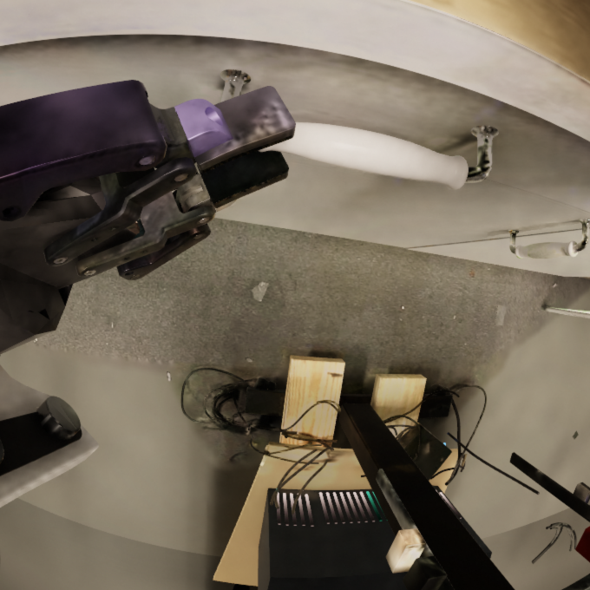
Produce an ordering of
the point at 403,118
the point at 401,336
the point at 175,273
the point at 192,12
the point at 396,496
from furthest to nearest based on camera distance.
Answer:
1. the point at 401,336
2. the point at 175,273
3. the point at 396,496
4. the point at 403,118
5. the point at 192,12

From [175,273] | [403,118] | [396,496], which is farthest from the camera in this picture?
[175,273]

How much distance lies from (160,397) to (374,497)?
0.67m

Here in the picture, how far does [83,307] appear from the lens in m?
0.90

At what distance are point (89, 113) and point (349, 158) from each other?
102 millimetres

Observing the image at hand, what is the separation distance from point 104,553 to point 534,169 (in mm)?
1649

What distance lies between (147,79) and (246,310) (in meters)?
0.82

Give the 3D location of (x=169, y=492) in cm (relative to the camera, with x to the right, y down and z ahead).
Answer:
(-39.3, 65.9, 97.9)

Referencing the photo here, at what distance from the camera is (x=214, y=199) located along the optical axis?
14.6cm

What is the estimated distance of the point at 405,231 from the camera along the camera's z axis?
564 millimetres

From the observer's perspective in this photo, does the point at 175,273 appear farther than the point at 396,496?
Yes

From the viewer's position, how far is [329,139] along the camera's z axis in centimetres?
13.3

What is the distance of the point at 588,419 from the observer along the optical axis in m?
1.12

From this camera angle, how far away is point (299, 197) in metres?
0.42

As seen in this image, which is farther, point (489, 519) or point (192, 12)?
point (489, 519)

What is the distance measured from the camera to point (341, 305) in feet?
3.16

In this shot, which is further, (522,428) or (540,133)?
(522,428)

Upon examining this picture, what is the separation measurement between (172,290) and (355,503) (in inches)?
30.06

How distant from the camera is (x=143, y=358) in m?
0.93

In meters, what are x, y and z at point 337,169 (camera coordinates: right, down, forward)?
(0.036, -0.102, 0.274)

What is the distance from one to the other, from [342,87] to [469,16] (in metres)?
0.09

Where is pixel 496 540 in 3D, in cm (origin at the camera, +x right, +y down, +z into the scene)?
(89.3, 113.1, 113.4)

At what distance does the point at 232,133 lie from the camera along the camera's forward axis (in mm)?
110
